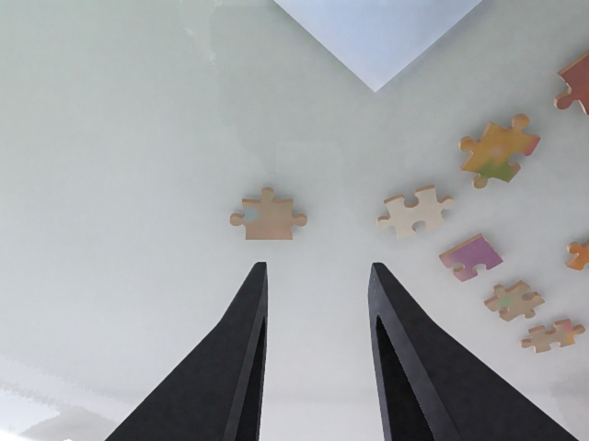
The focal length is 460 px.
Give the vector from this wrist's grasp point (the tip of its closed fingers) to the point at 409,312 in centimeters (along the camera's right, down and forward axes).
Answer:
(1.9, 0.4, -3.3)

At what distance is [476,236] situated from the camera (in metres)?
0.166

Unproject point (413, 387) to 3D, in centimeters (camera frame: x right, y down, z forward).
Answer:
(2.4, 3.4, 9.1)

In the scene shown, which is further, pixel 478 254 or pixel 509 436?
pixel 478 254

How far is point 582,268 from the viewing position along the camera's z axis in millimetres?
175

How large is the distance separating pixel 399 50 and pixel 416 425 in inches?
3.79

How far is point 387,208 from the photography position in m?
0.156

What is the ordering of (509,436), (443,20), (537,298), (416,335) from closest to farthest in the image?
(509,436) → (416,335) → (443,20) → (537,298)

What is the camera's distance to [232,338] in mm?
93

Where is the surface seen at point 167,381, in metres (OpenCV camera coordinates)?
(-0.022, 0.028, 0.080)

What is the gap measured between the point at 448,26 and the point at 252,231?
9.0cm

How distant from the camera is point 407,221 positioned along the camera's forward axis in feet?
0.525

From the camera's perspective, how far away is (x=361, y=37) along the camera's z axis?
119mm

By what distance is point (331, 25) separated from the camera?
11.7 cm

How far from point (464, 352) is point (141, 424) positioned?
60 millimetres

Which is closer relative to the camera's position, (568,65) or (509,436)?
(509,436)

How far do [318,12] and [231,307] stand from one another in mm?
76

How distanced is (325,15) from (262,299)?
0.243 ft

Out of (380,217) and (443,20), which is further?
(380,217)

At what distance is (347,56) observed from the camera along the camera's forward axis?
12.3 cm

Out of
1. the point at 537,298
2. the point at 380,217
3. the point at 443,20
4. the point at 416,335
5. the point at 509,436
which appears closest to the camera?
the point at 509,436

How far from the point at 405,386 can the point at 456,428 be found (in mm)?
48

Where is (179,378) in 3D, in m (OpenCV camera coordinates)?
(-0.020, 0.028, 0.081)

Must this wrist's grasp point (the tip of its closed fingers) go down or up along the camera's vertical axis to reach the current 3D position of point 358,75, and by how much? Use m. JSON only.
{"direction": "up", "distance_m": 0.057}

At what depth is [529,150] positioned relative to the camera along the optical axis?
0.141m

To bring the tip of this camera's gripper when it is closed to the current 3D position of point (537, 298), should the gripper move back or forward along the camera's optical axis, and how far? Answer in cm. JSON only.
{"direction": "forward", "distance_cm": 5.1}

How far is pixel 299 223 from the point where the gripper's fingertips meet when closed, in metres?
0.030
